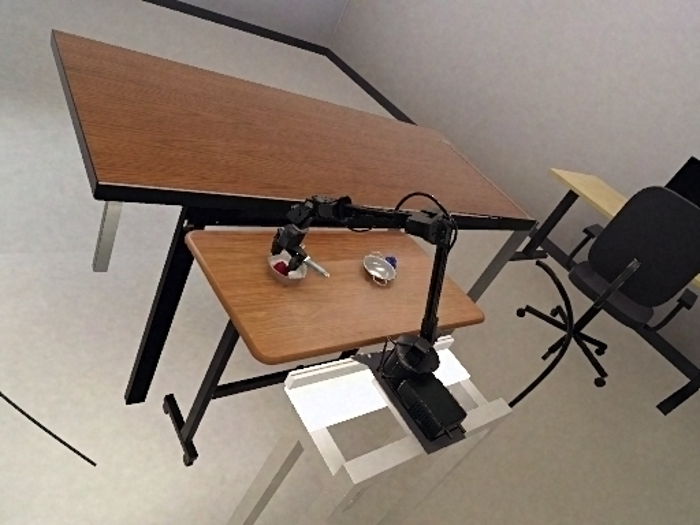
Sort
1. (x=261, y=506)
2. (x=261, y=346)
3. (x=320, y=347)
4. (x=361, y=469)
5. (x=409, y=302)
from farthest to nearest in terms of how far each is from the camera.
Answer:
(x=409, y=302) → (x=261, y=506) → (x=320, y=347) → (x=261, y=346) → (x=361, y=469)

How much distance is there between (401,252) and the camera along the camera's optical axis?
1.505 metres

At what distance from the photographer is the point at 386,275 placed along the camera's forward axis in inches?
53.05

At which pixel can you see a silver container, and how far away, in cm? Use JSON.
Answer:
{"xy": [376, 268], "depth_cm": 135.8}

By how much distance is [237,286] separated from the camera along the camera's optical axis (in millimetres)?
1063

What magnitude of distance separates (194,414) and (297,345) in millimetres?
598

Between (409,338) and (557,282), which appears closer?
(557,282)

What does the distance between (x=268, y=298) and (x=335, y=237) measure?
0.385m

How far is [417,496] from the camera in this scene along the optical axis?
4.464 ft

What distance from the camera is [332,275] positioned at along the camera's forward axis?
1251mm

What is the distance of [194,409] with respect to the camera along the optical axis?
1.419 meters

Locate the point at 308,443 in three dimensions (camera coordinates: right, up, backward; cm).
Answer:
(-7.8, -33.8, -93.1)

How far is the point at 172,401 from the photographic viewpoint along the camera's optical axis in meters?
1.571

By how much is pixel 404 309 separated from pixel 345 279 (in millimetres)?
169

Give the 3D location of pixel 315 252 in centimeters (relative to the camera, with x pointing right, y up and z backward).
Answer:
(-9.1, 2.7, -129.8)

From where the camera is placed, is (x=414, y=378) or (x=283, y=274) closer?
(x=414, y=378)

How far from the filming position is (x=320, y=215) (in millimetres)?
1010

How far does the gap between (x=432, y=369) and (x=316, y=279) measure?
361 mm
